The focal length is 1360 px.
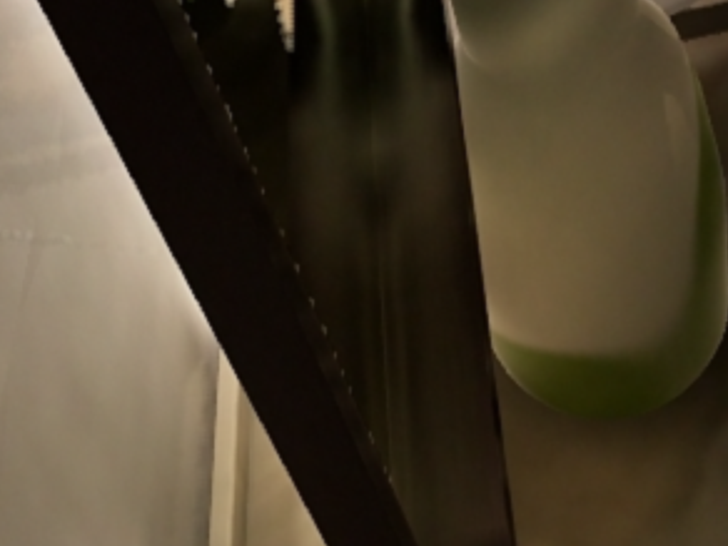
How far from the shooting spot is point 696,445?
0.31 metres

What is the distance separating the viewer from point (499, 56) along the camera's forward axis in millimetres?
274

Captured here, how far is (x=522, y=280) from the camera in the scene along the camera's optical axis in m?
0.29

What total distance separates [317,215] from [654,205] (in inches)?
4.44

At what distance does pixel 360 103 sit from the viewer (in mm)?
246

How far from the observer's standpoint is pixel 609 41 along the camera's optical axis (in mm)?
272

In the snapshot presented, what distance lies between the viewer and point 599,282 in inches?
11.09

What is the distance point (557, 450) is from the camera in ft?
1.04

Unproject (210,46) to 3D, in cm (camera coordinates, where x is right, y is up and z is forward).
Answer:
(-1.6, 2.4, 14.7)

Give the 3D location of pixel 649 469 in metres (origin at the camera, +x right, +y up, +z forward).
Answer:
(0.065, -0.045, 0.307)

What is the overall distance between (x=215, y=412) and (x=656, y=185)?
129mm

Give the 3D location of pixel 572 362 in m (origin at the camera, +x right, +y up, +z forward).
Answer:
(0.046, -0.020, 0.300)

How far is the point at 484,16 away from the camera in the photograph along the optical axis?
269 millimetres

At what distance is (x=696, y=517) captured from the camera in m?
0.29
